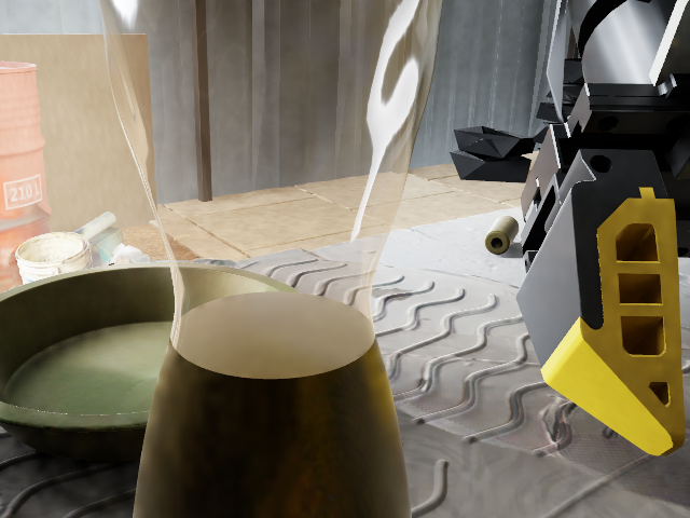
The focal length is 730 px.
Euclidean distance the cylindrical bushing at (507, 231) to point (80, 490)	29.0 cm
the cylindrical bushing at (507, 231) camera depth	43.3 cm
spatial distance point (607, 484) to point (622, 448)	2.3 cm
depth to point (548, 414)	26.5 cm
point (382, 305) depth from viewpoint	35.1 cm
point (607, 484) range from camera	22.7 cm
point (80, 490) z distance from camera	21.8 cm
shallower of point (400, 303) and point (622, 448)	point (622, 448)
